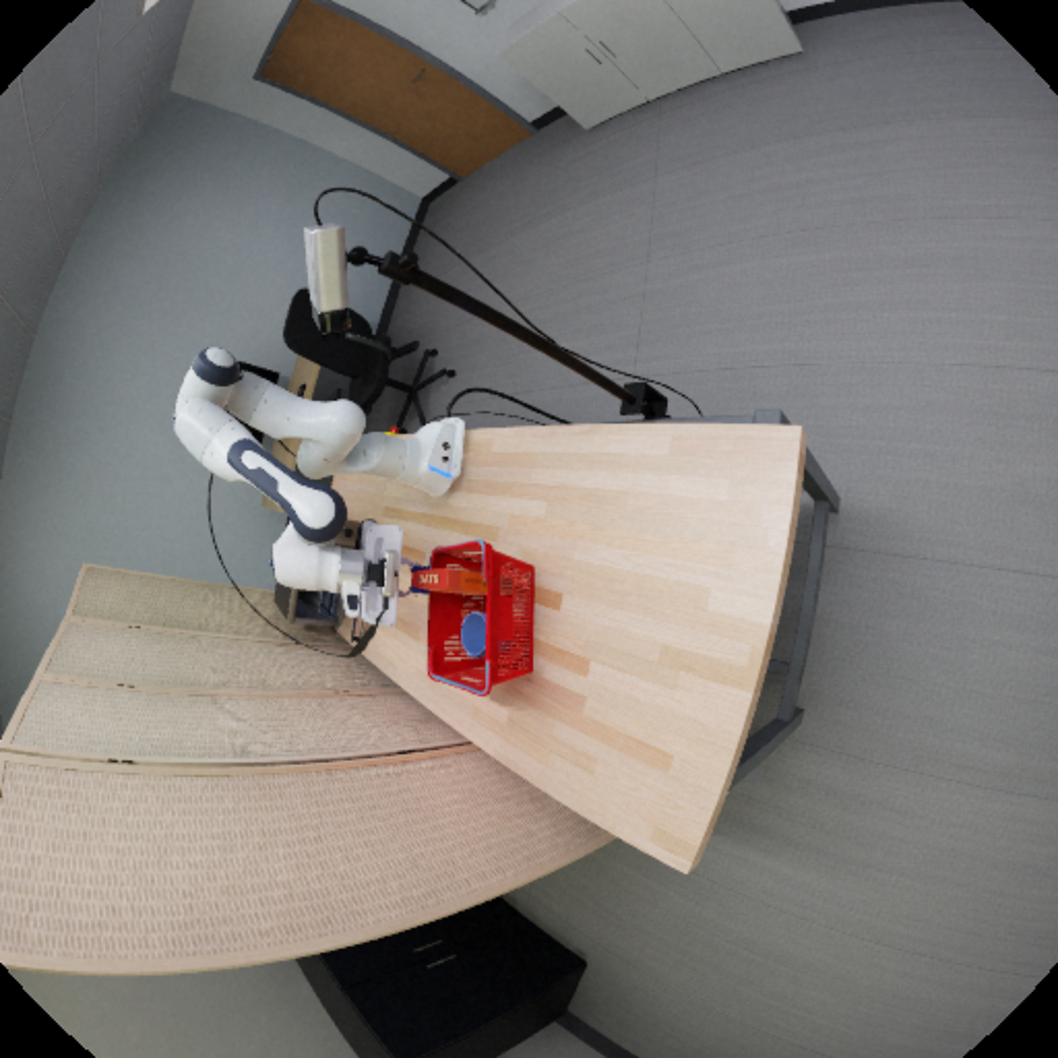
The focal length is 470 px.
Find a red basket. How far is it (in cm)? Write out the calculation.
Position in the image: (496, 608)
Edge pixels: (481, 539), (481, 696)
Size in pixels = 696 − 539 = 157 px
True size ≈ 29.3 cm
Depth = focal length × true size ÷ size in pixels = 470 × 29.3 ÷ 157 = 87.7 cm
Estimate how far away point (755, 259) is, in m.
1.477
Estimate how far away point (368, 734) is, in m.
0.987
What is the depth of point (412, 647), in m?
1.283
